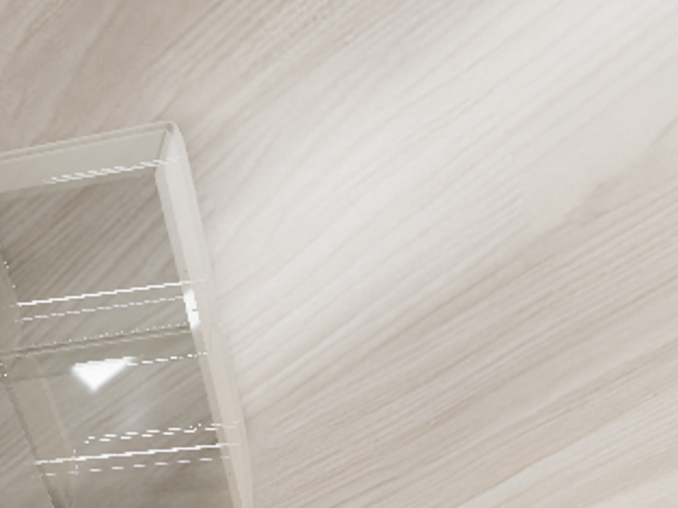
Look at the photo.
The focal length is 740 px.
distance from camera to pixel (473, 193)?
Around 21.1 centimeters
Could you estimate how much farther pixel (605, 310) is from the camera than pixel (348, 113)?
Around 3.7 centimeters
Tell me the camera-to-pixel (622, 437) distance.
Around 25.6 centimeters
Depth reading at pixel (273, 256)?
Around 21.2 centimeters
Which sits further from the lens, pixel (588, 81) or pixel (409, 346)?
Pixel (409, 346)
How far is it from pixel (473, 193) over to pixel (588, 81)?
Around 3.7 centimeters
